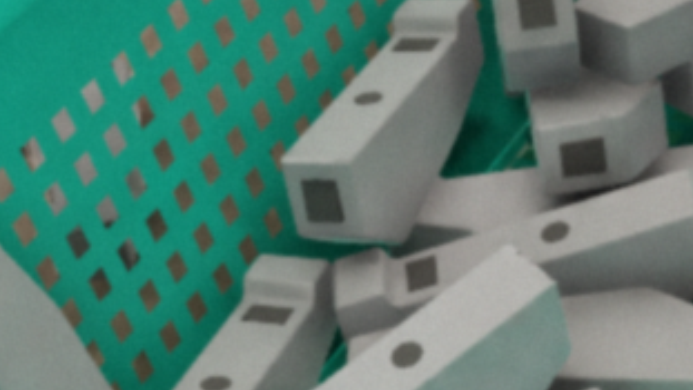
How far is the surface at <689, 337> from me, looking through this camera? Answer in centimeters. Leave out the unit.
27.7
the camera and the surface at <598, 335> less than 20cm apart? Write 1 for yes and 0 for no.
0
12cm: is the surface at <613, 119> farther than that from the camera? Write 1 for yes and 0 for no.
1
How far is the surface at <562, 284> from where the picture was taken? Answer in centimeters. Leave out the unit.
28.5
Calculate the distance from the surface at <502, 293> to the surface at <12, 159>. Answer in centimeters. Leave out the unit.
5.2
Depth of the surface at <12, 159> from the viewer? Answer in centimeters. Leave out the unit.
27.0
I need the actual distance from the surface at <598, 335> to the surface at <689, 337>, not the on-screen one. Answer in centimeters. Leave out the unit.
1.0
